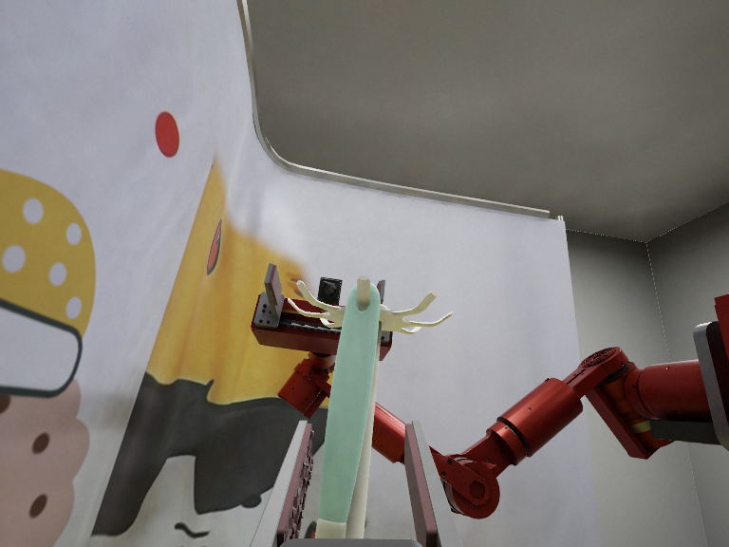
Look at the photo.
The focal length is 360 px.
Q1. Given the ladle at (x=339, y=461) and the surface at (x=431, y=192), return the one farther from the camera.
A1. surface at (x=431, y=192)

Q2. Given the surface at (x=271, y=301) and the surface at (x=705, y=360), return the one farther from the camera.
A2. surface at (x=705, y=360)

Q3. Given the surface at (x=702, y=353) and the surface at (x=297, y=368), return the one farther from the camera.
A3. surface at (x=297, y=368)

Q4. Given the surface at (x=360, y=424) and the surface at (x=314, y=369), return the one farther from the camera.
A4. surface at (x=314, y=369)

Q5. How far is the ladle at (x=339, y=461) located from the surface at (x=702, y=353)? Report lengths in cm. Just the number.
A5. 47.4

Q6. Compute the norm of the vector from the surface at (x=360, y=424) to the surface at (x=297, y=368). Report lengths in cm. Just the number.
A6. 42.0

